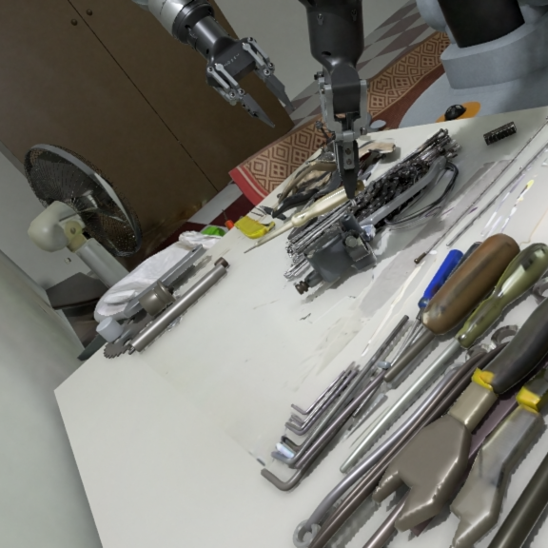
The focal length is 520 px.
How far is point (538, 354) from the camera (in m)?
0.358
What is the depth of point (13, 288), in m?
1.816
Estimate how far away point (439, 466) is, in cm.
33.3
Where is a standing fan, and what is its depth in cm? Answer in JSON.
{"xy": [66, 190], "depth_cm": 157.2}
